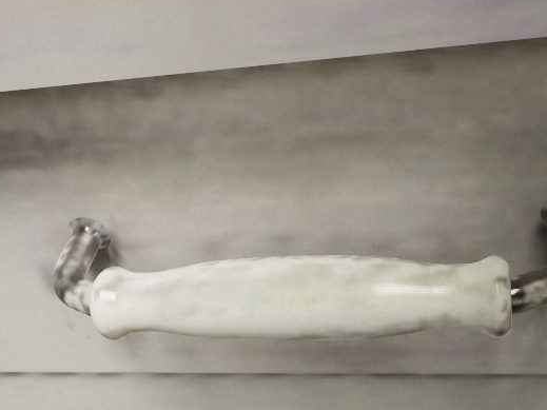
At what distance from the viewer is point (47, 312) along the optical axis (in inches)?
9.48

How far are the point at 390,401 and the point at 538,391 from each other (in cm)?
4.9

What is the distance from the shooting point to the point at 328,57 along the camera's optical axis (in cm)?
13.4

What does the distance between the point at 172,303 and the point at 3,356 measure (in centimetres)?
12.1

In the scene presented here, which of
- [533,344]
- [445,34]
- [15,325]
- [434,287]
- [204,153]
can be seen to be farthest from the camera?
[15,325]

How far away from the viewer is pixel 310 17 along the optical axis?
0.424ft

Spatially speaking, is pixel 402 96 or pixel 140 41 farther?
pixel 402 96

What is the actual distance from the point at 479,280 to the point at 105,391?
169mm

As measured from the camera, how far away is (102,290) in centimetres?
17.8

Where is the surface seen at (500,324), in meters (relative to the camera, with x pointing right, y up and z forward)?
(0.049, -0.025, 0.152)

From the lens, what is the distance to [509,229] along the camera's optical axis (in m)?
0.181

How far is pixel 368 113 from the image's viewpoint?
166mm

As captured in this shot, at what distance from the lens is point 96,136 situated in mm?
185

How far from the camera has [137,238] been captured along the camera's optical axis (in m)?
0.208

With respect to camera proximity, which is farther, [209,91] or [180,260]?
[180,260]

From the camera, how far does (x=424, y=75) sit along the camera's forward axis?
156 millimetres

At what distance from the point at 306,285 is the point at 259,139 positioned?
0.124ft

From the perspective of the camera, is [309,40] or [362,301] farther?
[362,301]

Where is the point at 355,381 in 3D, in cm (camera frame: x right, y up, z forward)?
(2.8, -5.9, 24.1)

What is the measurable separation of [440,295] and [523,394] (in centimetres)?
9.6

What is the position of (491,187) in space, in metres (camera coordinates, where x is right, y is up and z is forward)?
(0.053, 0.004, 0.173)

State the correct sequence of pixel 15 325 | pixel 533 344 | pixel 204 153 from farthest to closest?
pixel 15 325 > pixel 533 344 > pixel 204 153

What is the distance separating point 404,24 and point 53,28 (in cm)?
6.6
